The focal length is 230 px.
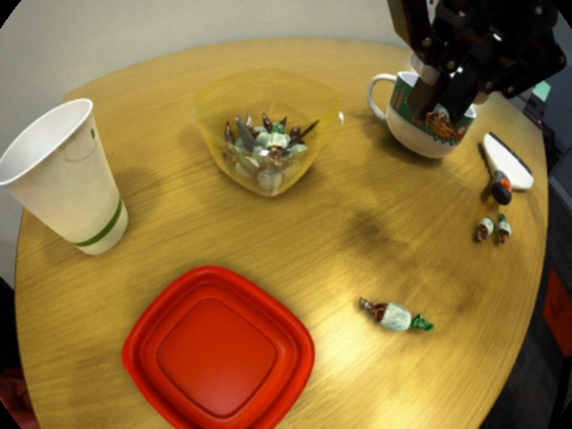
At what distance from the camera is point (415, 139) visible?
24.9 centimetres

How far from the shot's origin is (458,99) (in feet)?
0.34

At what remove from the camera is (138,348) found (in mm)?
116

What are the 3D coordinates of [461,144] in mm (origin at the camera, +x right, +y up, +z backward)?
(323, 129, -334)

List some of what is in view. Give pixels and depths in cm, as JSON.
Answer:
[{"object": "white paper cup", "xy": [76, 172], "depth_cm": 10.1}, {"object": "transparent yellow container", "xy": [241, 93], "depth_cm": 21.7}]

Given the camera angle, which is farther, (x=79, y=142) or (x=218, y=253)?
(x=218, y=253)

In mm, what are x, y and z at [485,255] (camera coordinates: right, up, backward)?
(224, -46, -194)

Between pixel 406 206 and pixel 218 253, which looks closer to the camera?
pixel 218 253

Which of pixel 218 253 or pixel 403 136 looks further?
pixel 403 136

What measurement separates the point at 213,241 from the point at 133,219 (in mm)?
82

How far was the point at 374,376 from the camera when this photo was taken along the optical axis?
0.414 feet

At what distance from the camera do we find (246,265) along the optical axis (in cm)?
17.0

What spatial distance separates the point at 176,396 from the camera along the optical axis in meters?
0.10

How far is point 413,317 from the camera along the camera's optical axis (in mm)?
153

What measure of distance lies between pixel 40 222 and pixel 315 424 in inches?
12.85

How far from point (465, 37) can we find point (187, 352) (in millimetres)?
231

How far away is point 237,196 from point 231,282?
85 mm

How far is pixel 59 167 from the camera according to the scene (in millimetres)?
87
